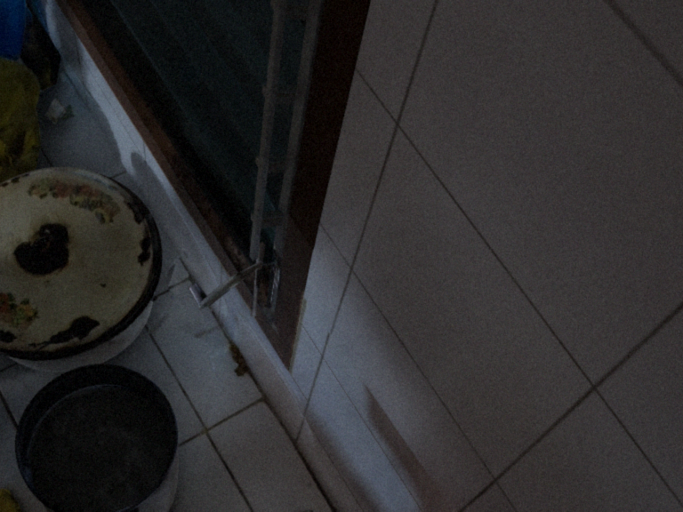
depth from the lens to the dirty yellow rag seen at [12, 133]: 1285 millimeters
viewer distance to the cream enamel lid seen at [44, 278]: 1128 millimeters
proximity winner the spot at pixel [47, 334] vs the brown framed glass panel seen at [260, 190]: the brown framed glass panel seen at [260, 190]
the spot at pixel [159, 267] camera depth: 1184 millimeters
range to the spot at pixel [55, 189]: 1189 millimeters
